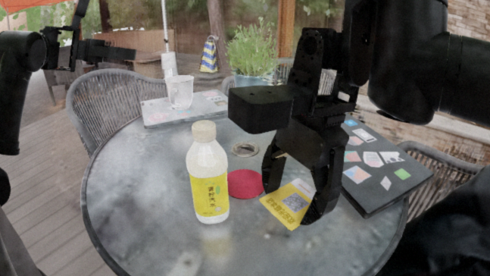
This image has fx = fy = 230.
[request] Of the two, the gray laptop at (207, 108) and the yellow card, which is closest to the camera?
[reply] the yellow card
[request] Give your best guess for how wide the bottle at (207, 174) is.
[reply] approx. 5.0 cm
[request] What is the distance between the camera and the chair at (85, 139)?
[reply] approx. 60.9 cm
